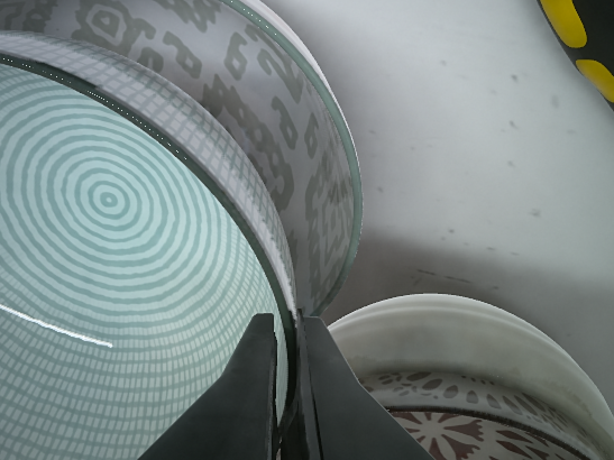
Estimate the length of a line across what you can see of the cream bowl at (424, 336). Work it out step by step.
Actual span ≈ 7.5 cm
Edge pixels: (345, 316), (604, 400)
Span in the image = √((604 − 345)² + (400 − 316)²) = 272 px
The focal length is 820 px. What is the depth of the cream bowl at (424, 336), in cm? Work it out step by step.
Depth = focal length × actual span ÷ span in the image = 820 × 7.5 ÷ 272 = 22.6 cm
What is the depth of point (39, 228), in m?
0.20
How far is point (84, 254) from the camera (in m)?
0.21
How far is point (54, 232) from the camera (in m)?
0.20
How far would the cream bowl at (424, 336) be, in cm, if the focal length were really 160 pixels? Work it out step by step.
Depth = focal length × actual span ÷ span in the image = 160 × 7.5 ÷ 272 = 4.4 cm
